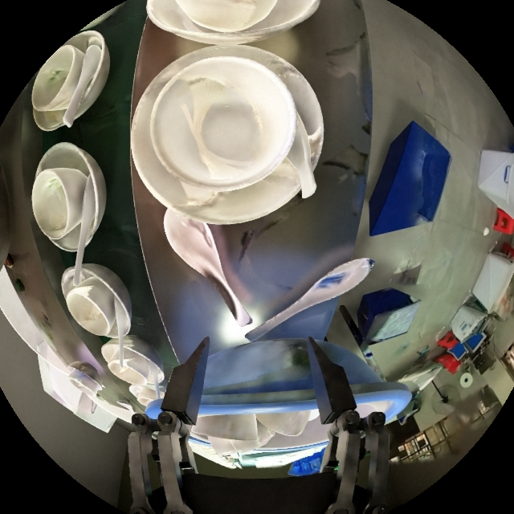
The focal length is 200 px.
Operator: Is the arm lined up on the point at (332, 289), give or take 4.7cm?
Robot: no
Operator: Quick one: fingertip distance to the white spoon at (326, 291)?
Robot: 9.8cm
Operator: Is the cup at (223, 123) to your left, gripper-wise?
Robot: yes
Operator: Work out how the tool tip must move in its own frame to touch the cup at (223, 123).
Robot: 2.4cm left / 13.9cm up / 4.6cm forward
